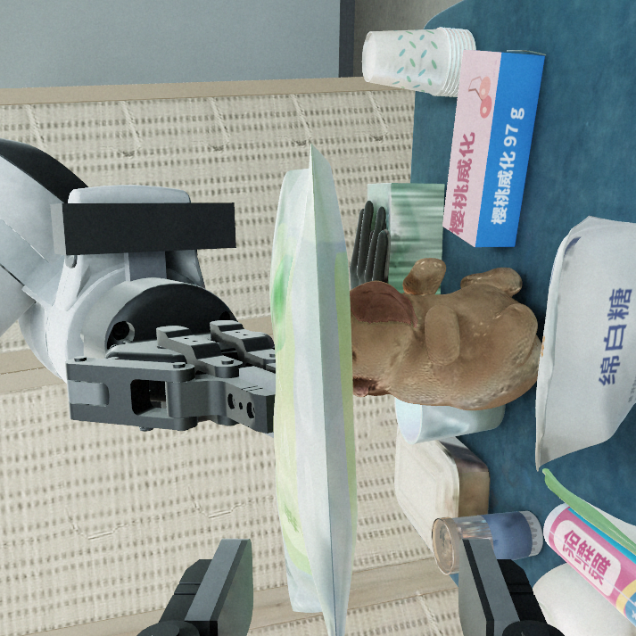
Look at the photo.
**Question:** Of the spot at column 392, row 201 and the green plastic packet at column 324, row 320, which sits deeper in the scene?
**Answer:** the spot at column 392, row 201

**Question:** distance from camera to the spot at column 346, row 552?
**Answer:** roughly 208 millimetres

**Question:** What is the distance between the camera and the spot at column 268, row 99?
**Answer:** roughly 1317 millimetres

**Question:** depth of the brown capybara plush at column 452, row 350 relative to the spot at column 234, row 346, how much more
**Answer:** roughly 271 millimetres

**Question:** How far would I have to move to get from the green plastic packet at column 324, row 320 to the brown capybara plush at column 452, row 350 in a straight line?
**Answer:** roughly 429 millimetres

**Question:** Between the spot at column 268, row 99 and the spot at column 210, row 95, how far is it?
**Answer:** roughly 104 millimetres

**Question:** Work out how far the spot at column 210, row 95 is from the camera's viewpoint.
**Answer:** roughly 1292 millimetres

